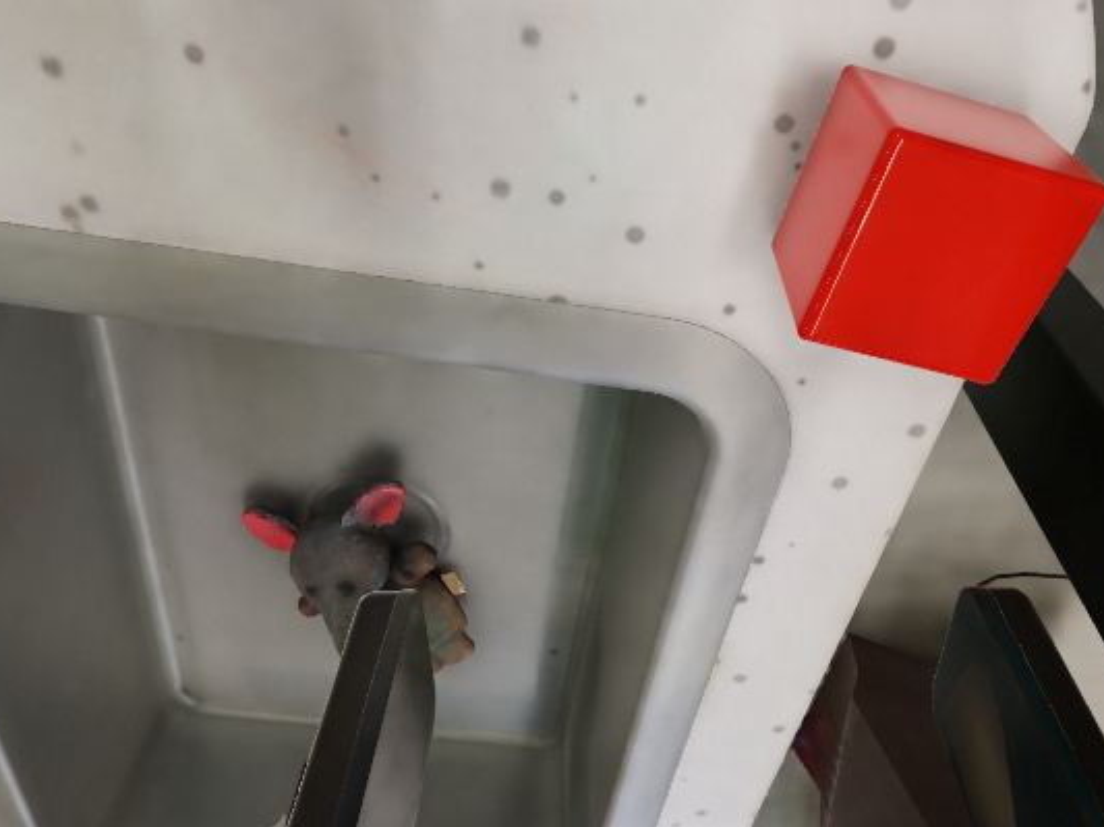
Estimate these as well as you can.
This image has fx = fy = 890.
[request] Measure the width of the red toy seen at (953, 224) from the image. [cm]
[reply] 3.8
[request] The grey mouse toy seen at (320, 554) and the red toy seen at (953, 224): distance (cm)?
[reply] 20.2
